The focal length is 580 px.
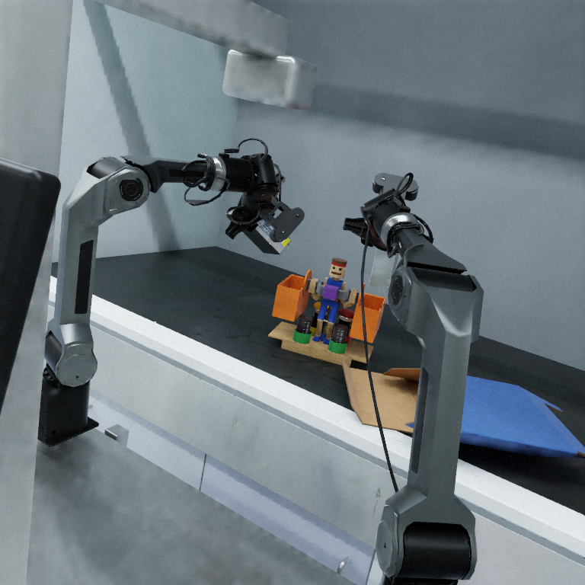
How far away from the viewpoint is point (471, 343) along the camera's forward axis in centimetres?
152.7

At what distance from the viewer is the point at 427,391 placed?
64.0 centimetres

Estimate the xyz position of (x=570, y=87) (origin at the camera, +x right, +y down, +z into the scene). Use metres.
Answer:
(0.678, -0.500, 1.422)

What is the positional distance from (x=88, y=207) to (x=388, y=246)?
0.429m

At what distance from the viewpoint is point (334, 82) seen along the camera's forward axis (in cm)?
174.9

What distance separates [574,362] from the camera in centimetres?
149.9

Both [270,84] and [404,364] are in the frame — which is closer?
[270,84]

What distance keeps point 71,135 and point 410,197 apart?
2.911 ft

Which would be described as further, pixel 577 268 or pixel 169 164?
pixel 577 268

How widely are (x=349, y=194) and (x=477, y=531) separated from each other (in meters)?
1.128

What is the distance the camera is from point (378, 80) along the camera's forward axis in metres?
1.675

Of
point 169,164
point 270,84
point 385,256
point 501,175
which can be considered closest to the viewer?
point 270,84

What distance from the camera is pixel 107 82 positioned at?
148.6cm

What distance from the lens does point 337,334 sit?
1.201 m

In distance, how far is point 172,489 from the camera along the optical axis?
885mm

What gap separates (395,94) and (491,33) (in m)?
0.288

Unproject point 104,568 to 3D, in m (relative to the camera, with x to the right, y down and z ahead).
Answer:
(-0.229, 0.337, 0.713)
